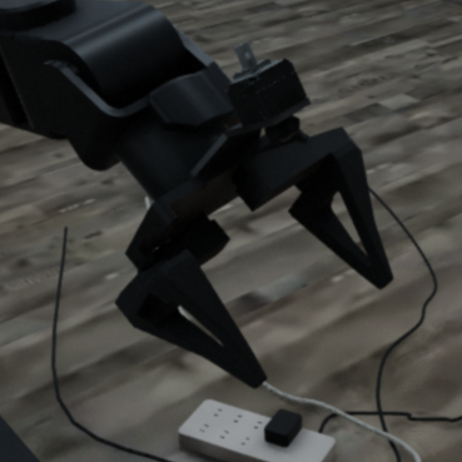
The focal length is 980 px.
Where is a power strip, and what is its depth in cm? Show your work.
Location: (258, 447)
Edges: (192, 414), (331, 460)
Apparent size = √((331 − 192)² + (460 − 414)²) = 146 px
Real size ≈ 23.2 cm
Distance from the camera = focal length × real size / apparent size = 980 × 23.2 / 146 = 155.7 cm
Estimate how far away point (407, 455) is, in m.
1.490
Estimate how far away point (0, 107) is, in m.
0.595
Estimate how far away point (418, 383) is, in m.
1.635
